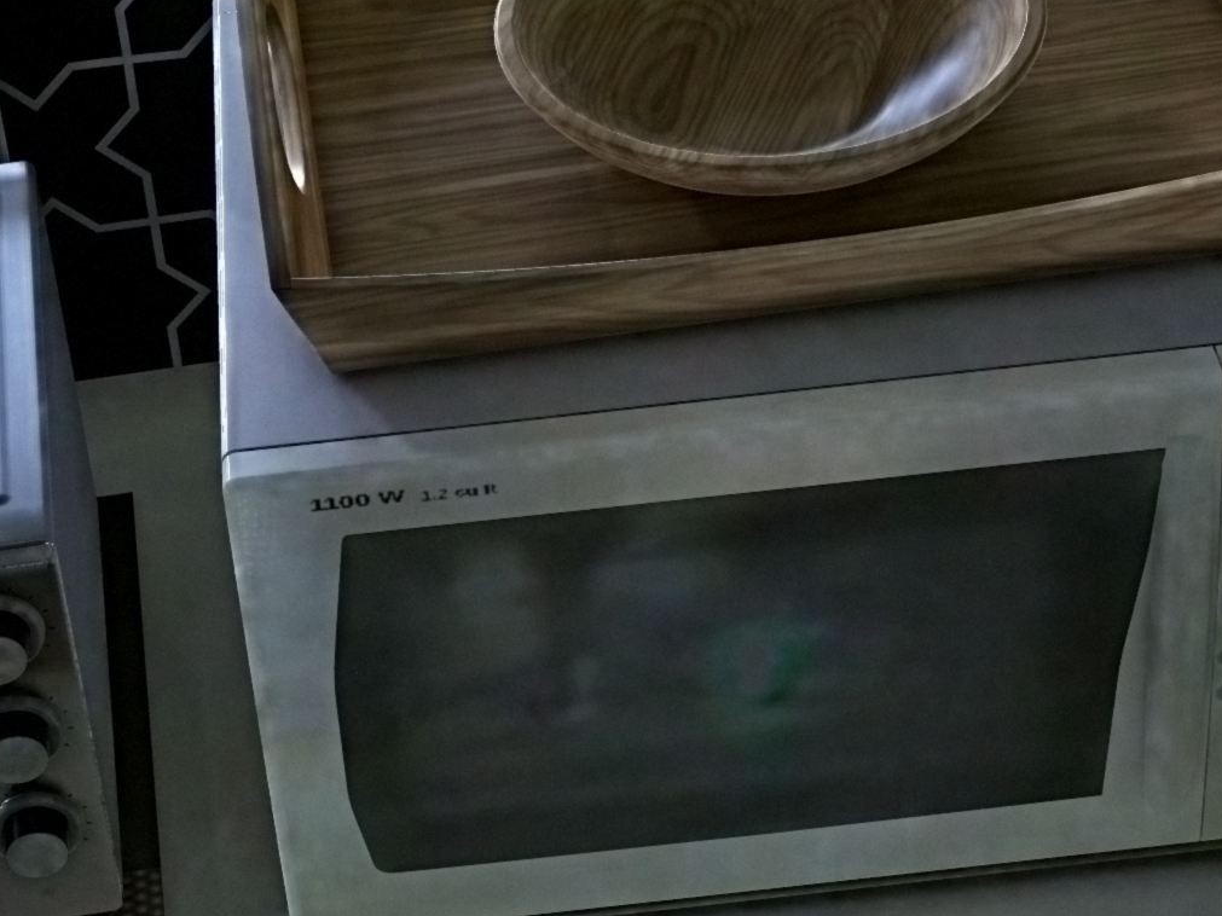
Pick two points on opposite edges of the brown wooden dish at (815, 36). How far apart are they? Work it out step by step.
Physical size ≈ 25.1 cm
Opposite edges: (494, 31), (1045, 31)
Apparent size = 1045 − 494 = 551 px
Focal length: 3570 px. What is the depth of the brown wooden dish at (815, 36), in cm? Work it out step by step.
Depth = focal length × physical size / apparent size = 3570 × 25.1 / 551 = 162.6 cm
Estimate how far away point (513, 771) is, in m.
1.606
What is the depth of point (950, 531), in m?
1.541
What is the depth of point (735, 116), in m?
1.661
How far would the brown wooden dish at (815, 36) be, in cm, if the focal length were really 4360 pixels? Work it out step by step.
Depth = focal length × physical size / apparent size = 4360 × 25.1 / 551 = 198.6 cm
